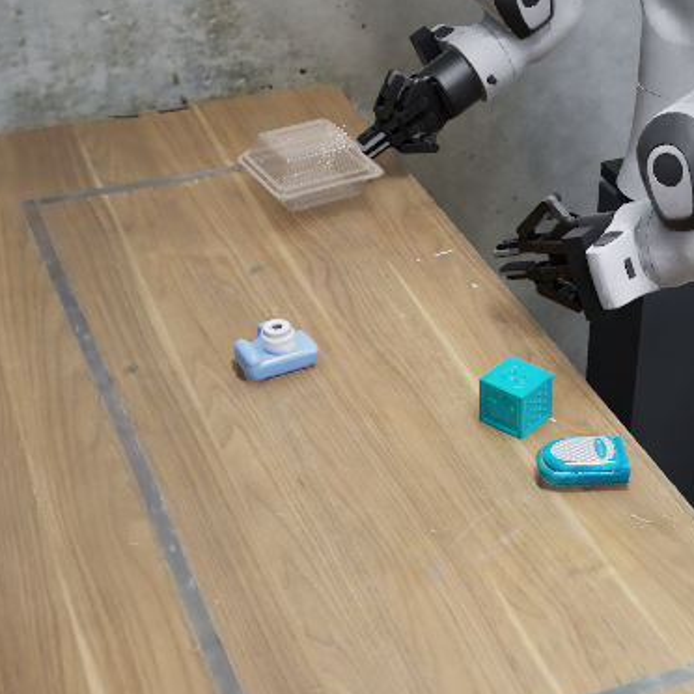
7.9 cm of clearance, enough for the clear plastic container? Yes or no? No
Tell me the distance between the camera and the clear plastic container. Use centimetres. 163 cm
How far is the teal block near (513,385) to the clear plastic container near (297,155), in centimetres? 51 cm
